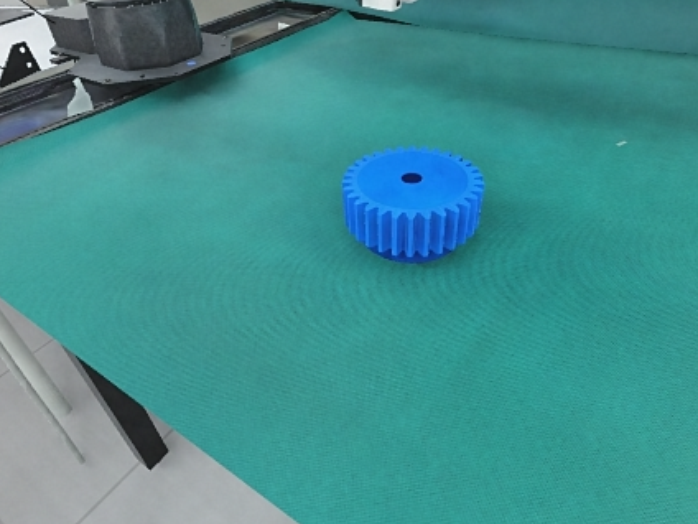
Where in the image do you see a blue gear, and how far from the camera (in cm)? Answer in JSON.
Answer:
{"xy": [381, 206], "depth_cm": 30.4}

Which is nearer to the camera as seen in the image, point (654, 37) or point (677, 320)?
point (677, 320)

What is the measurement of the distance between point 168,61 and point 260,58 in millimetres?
166

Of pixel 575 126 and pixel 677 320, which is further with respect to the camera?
pixel 575 126

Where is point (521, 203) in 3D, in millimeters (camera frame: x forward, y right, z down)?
(380, 137, -47)

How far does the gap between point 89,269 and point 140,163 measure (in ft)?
0.531

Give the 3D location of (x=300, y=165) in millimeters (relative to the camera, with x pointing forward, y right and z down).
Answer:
(447, -46, -92)

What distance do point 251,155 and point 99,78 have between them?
0.247 meters

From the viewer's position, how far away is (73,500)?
0.953 meters

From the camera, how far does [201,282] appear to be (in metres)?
0.328

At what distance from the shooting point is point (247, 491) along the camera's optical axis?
3.121 feet

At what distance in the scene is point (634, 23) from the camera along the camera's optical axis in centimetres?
62.4

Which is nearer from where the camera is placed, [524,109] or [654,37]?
[524,109]

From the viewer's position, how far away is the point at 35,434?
106.8 cm

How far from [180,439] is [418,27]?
95.9 centimetres

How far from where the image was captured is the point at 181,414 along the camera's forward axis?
0.250m

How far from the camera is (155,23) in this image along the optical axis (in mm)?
543

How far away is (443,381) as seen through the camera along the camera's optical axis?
25.8 cm
